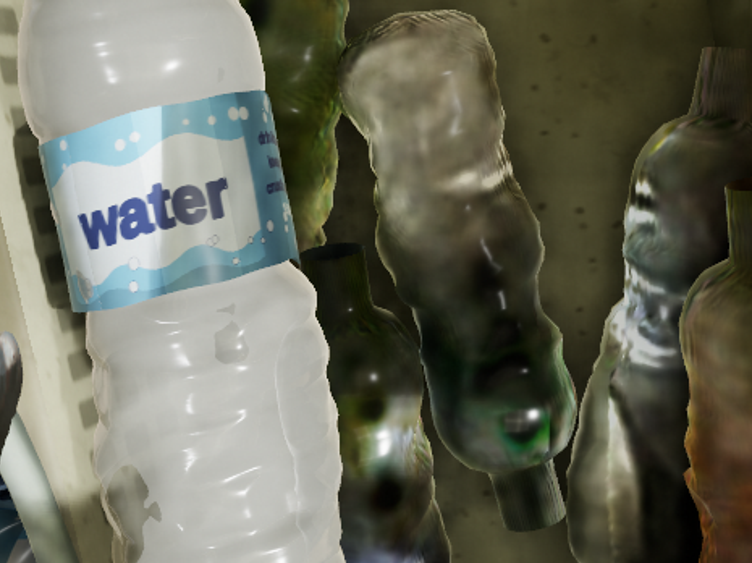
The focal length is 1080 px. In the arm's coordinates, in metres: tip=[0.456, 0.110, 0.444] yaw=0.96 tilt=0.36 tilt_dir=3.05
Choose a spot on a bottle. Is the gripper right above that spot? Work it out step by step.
Bottle: at (487, 327)
Spot straight below the gripper: (523, 174)
Offset right in the picture ≈ -0.016 m
Offset up in the picture ≈ -0.056 m
Picture right, in the arm's axes = (cos(yaw), sin(yaw)) = (cos(0.96), sin(0.96)) = (0.574, 0.819)
Picture up, in the arm's axes = (-sin(yaw), cos(yaw)) = (-0.819, 0.574)
Move = offset right * picture right + offset up * picture up = -0.016 * (0.574, 0.819) + (-0.056) * (-0.819, 0.574) = (0.037, -0.045) m
New position = tip + move = (0.456, 0.110) + (0.037, -0.045) = (0.493, 0.065) m
Distance to move = sqrt(0.037^2 + (-0.045)^2) = 0.058 m
Lined up (within 0.02 m)? 0.058 >= 0.02, so no
